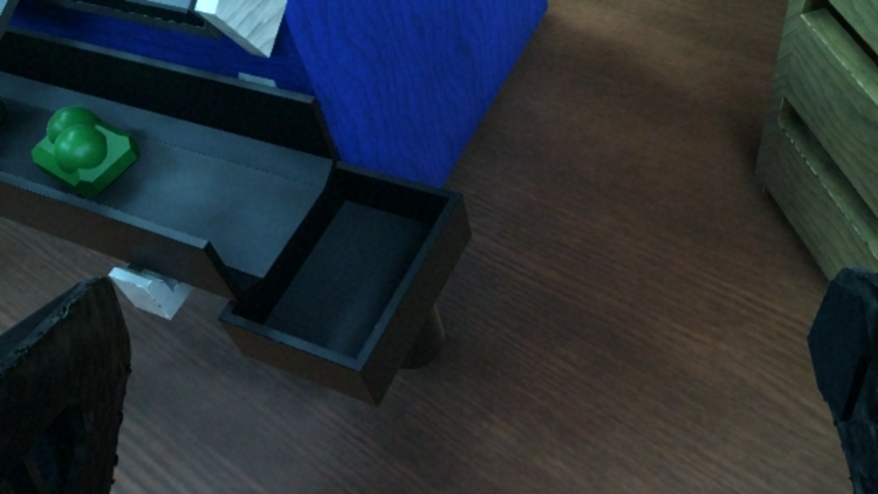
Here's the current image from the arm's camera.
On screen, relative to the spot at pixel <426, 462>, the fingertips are higher.
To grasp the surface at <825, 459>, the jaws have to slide right.
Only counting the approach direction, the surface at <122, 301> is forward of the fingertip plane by 177 millimetres.
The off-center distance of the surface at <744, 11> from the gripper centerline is 139 millimetres right.
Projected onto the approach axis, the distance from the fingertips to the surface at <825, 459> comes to 82 millimetres.
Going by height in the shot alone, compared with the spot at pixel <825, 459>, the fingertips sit higher.
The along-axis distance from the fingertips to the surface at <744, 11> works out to 295 millimetres.
